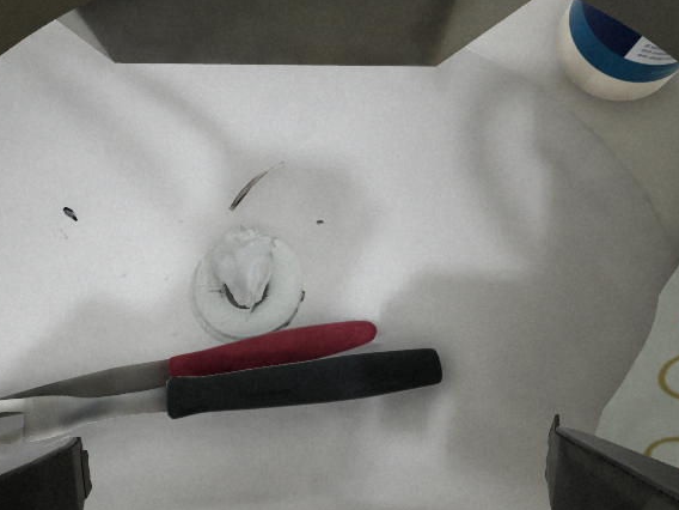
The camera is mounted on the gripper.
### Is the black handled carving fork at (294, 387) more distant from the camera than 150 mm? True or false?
true

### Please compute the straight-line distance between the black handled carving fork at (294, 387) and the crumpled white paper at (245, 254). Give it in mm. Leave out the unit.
83

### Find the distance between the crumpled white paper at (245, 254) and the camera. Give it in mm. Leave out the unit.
293

